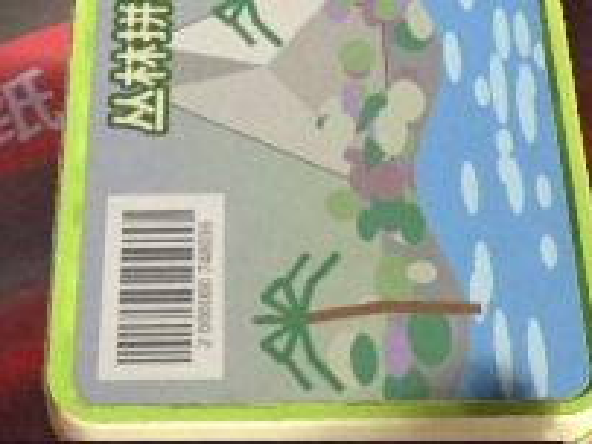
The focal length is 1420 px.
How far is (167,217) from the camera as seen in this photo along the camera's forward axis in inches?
6.75

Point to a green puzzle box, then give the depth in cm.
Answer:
(330, 89), 18.1 cm

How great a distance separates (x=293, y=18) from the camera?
0.611 feet

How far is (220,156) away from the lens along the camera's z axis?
0.176m

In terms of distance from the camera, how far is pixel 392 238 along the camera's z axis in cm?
17.0

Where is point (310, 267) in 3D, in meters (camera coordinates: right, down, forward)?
(0.002, 0.005, 0.168)

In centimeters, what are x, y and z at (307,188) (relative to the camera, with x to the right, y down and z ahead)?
(0.1, -0.4, 17.4)

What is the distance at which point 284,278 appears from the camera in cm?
16.8

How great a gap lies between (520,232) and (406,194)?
0.014 metres

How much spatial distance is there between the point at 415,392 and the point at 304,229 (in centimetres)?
2.4

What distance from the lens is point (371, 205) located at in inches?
6.79

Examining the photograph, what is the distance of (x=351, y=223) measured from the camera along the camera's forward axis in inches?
6.75

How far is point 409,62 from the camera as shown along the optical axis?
0.183 metres
